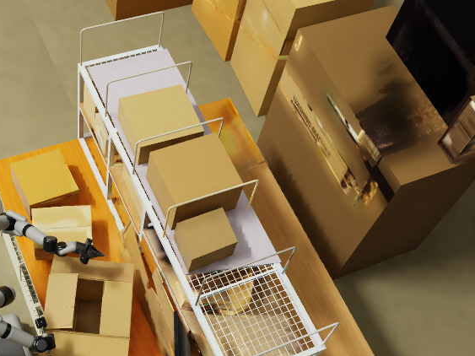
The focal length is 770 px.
Input: Please check if the cardboard carton at [212, 237]'s width goes beyond 20 centimeters.
[A] Yes
[B] No
Output: [A]
Input: Who's closer to the camera, the cardboard box at [56, 180] or the cardboard carton at [212, 237]?
[A] the cardboard carton
[B] the cardboard box
Output: [A]
